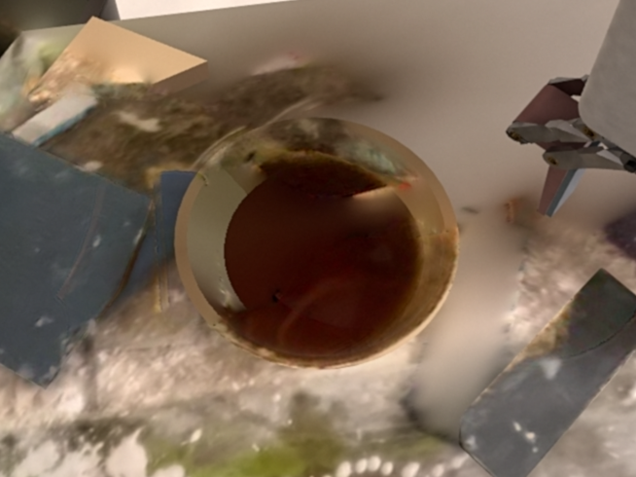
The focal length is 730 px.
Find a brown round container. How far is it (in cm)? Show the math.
Pixel: (328, 275)
Edge pixels: (174, 243), (459, 243)
Apparent span = 459 − 174 = 285 px
Actual span ≈ 17.4 cm
Depth = focal length × actual span / apparent span = 730 × 17.4 / 285 = 44.6 cm
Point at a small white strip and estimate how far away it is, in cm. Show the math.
Pixel: (61, 126)
Edge pixels: (26, 142), (94, 96)
Apparent span = √((94 − 26)² + (142 − 96)²) = 82 px
Actual span ≈ 6.1 cm
Depth = focal length × actual span / apparent span = 730 × 6.1 / 82 = 54.3 cm
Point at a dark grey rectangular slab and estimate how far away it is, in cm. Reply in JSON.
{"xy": [556, 395], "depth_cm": 43.0}
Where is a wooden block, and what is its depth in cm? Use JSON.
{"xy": [85, 61], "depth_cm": 56.5}
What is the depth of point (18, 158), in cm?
53.8
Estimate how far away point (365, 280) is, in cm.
46.6
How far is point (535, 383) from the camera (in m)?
0.43
